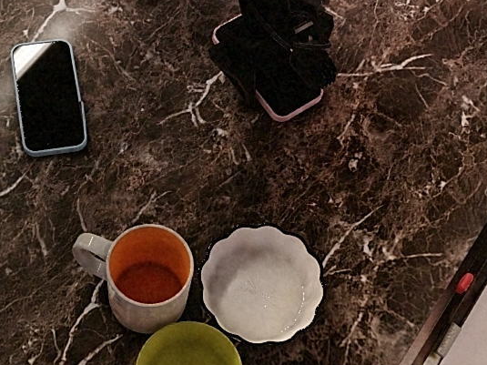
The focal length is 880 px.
Q: With the gripper opened to 10 centimeters, will the white scalloped bowl seen at (267,295) fit between the fingers? (Y/N)
A: N
Q: Please work out how wide the black phone seen at (35,78) is.
A: 7 centimeters
Q: Tell me how far into the scene the black phone seen at (35,78) sits, measured from the camera.
A: 108 centimeters
